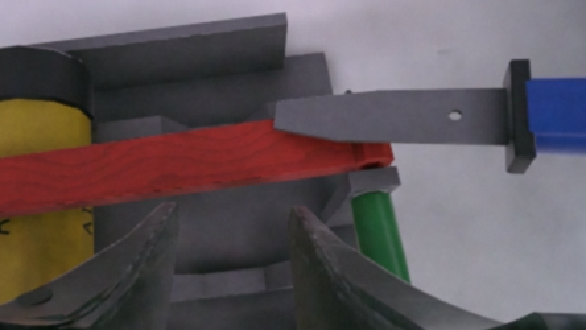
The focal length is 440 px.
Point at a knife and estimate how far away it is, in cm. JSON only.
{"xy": [554, 104], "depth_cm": 13.5}
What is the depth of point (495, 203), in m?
0.261
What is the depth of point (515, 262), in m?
0.249
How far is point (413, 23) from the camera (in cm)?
30.7
